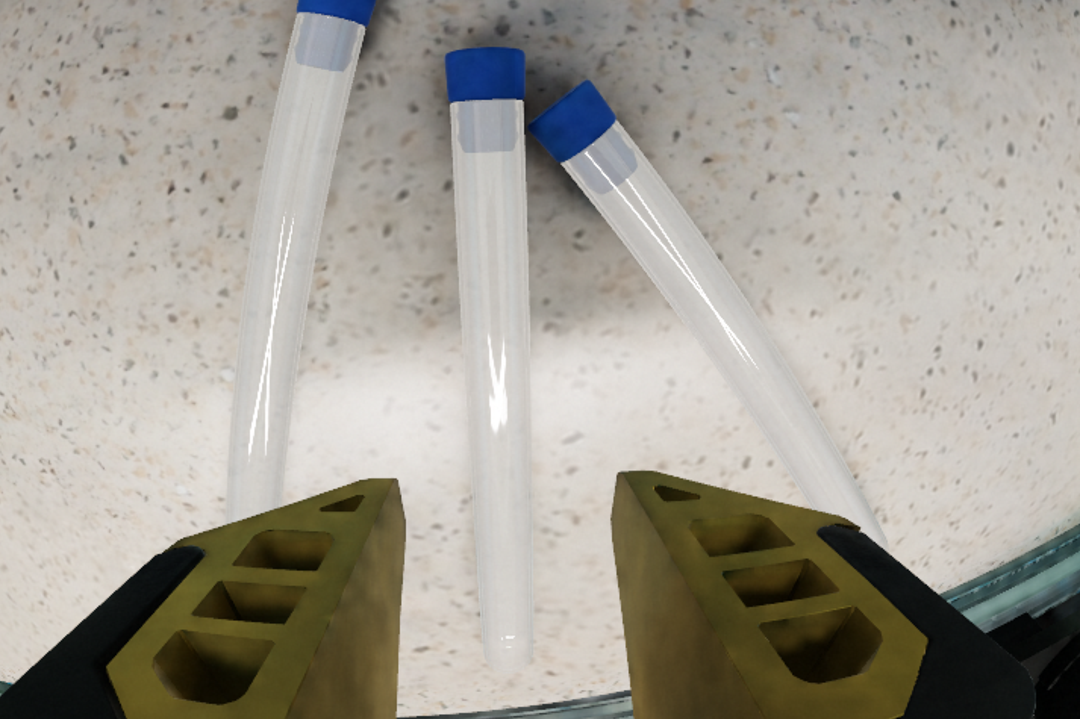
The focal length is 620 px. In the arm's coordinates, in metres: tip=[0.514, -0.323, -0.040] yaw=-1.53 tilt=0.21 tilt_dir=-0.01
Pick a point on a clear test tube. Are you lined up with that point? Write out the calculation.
Clear test tube: pixel (496, 506)
Going straight down, the gripper lands at: (502, 413)
Offset right in the picture ≈ -0.002 m
Offset up in the picture ≈ -0.024 m
Picture right, in the arm's axes = (cos(yaw), sin(yaw)) = (cos(-1.53), sin(-1.53)) = (0.041, -0.999)
Picture up, in the arm's axes = (-sin(yaw), cos(yaw)) = (0.999, 0.041)
Move = offset right × picture right + offset up × picture up = -0.002 × (0.041, -0.999) + (-0.024) × (0.999, 0.041) = (-0.024, 0.001) m
New position = tip + move = (0.514, -0.323) + (-0.024, 0.001) = (0.490, -0.322) m
Length of the move = √((-0.024)² + 0.001²) = 0.024 m
Lined up (within 0.02 m)? 0.024 ≥ 0.02, so no
